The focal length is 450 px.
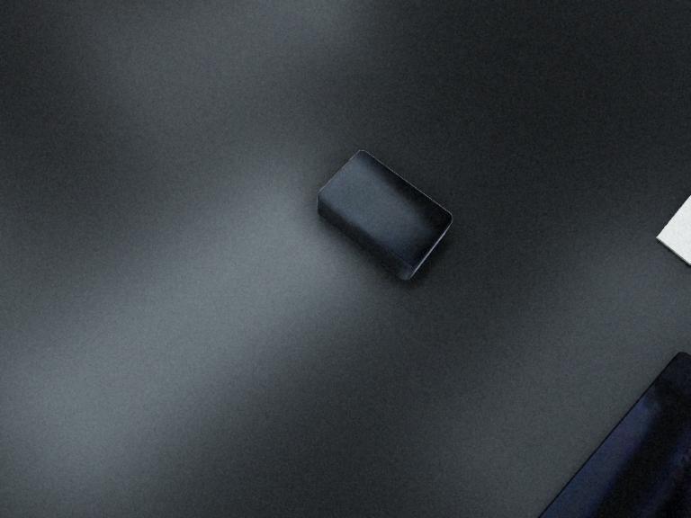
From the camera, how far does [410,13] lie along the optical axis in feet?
0.781

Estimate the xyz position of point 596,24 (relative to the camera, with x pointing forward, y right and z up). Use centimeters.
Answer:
(25.2, 14.0, 13.1)

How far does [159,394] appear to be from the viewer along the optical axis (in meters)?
0.152

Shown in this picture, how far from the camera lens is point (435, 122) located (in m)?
0.212

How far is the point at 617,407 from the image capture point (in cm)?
16.9

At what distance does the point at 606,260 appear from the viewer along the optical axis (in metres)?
0.194

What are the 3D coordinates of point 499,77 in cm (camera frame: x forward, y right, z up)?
(22.8, 7.8, 9.2)

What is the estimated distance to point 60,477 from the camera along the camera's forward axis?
0.140 m

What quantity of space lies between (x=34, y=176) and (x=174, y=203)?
0.055 m

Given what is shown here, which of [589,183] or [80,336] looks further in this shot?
[589,183]

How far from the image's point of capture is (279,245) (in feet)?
0.585

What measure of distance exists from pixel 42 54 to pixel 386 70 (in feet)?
0.511

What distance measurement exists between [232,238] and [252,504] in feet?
0.307

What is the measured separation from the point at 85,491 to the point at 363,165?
144 millimetres

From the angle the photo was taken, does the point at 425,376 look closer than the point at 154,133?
Yes

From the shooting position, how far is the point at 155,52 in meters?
0.208

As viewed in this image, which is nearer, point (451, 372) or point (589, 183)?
point (451, 372)

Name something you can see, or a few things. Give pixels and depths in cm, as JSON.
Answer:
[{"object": "small black box", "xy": [381, 205], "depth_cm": 17.2}]
